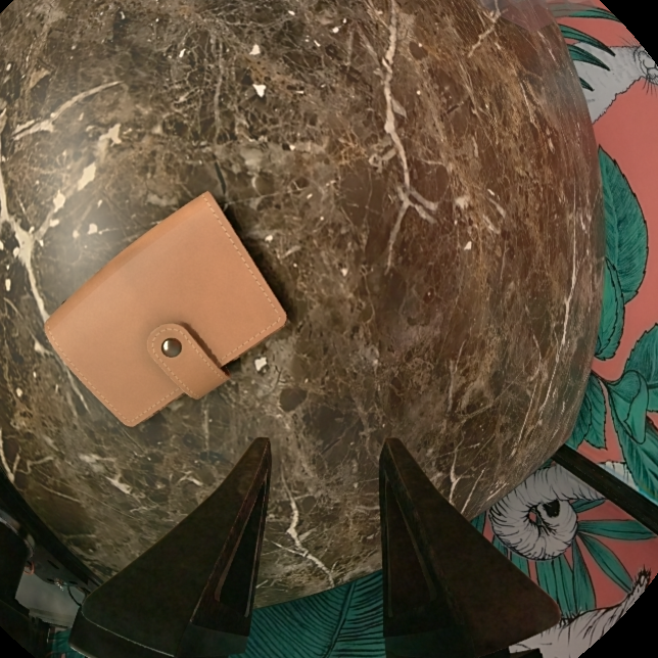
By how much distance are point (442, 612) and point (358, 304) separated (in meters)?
0.150

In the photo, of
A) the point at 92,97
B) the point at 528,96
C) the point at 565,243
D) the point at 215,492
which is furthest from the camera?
the point at 565,243

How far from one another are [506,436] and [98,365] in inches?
14.43

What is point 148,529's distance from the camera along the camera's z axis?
163mm

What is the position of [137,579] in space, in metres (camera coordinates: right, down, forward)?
(-0.033, 0.046, 0.032)

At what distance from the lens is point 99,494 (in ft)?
0.467

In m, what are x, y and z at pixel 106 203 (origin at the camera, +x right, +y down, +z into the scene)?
(-0.107, -0.061, 0.108)

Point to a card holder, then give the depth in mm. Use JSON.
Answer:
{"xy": [216, 310], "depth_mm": 126}

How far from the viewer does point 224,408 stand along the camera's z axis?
15.9cm

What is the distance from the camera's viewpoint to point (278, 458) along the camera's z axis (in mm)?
181

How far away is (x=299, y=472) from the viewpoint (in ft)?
0.624

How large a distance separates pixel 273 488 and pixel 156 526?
100 mm

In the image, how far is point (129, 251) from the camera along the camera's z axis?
0.344 ft

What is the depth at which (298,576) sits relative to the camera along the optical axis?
23.6 centimetres

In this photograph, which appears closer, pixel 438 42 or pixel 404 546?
pixel 404 546

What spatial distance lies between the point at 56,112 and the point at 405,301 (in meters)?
0.236

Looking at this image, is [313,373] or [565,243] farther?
[565,243]

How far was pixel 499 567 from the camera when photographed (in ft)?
0.128
